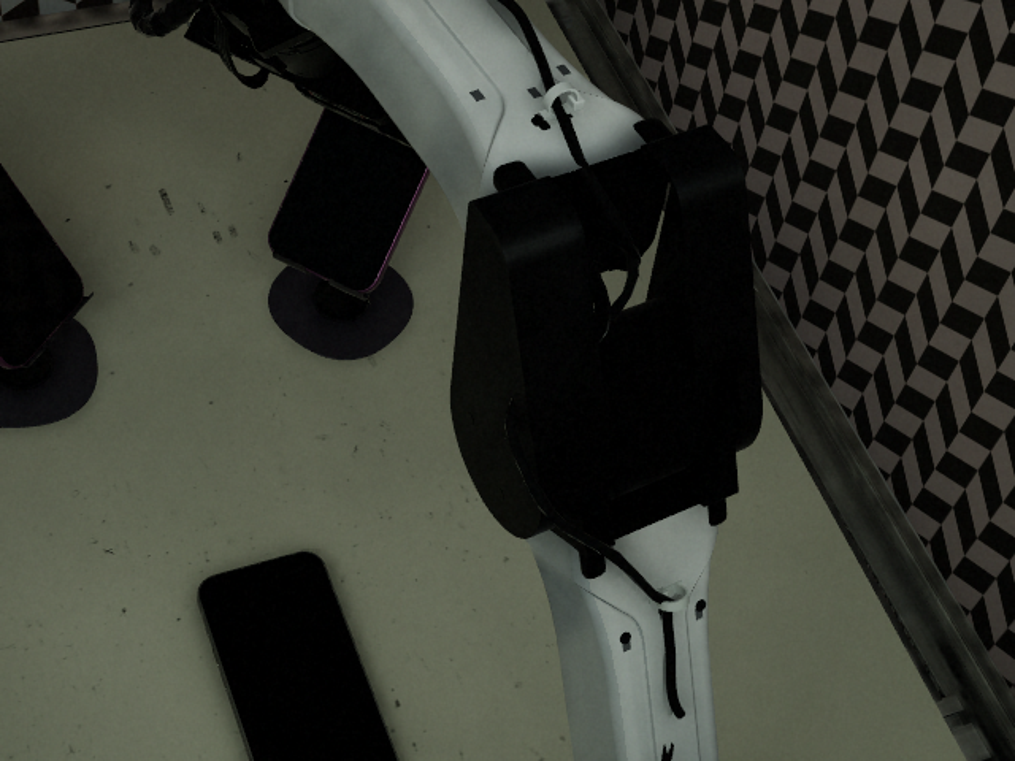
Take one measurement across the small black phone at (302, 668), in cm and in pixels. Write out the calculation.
Real span ~ 7.2 cm
Edge pixels: (226, 694), (358, 650)
Apparent span = sqrt((358 - 226)**2 + (694 - 650)**2) = 139 px
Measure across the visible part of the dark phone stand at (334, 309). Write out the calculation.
Real span ~ 8.6 cm
Edge pixels: (268, 302), (410, 317)
Apparent span = sqrt((410 - 268)**2 + (317 - 302)**2) = 143 px
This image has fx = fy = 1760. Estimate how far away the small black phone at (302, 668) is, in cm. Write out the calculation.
Distance = focal length * real span / apparent span = 1760 * 7.2 / 139 = 91.2 cm
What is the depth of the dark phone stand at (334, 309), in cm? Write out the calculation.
Distance = focal length * real span / apparent span = 1760 * 8.6 / 143 = 105.8 cm
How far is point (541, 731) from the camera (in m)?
0.925
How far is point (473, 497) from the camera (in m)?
1.003
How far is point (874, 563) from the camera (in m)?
1.064
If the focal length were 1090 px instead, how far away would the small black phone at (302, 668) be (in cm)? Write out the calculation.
Distance = focal length * real span / apparent span = 1090 * 7.2 / 139 = 56.5 cm
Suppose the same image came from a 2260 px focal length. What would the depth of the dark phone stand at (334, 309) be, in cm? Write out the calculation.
Distance = focal length * real span / apparent span = 2260 * 8.6 / 143 = 135.9 cm
